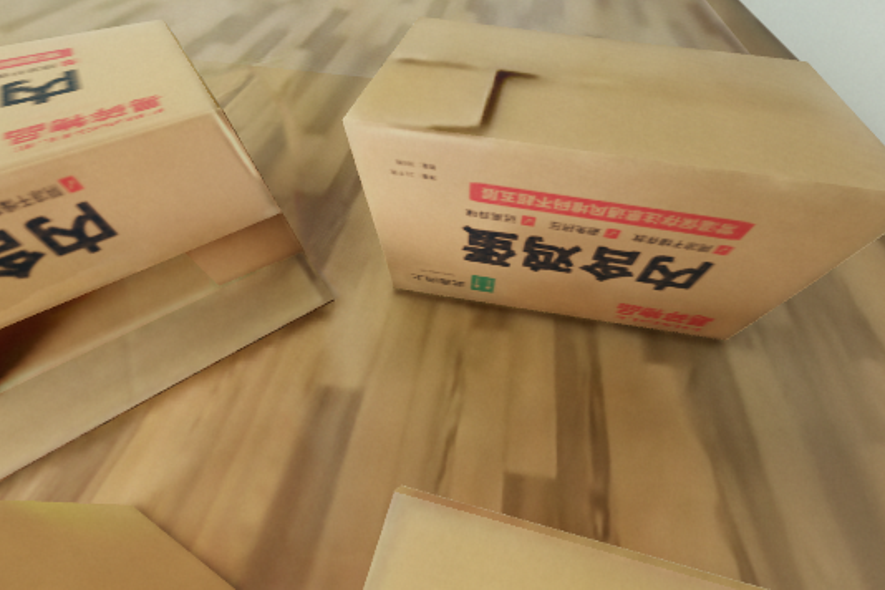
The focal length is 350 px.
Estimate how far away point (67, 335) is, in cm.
56.1
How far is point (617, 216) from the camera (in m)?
0.424
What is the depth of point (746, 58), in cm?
52.0
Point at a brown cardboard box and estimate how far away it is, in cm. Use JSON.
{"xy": [637, 216], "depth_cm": 42.0}
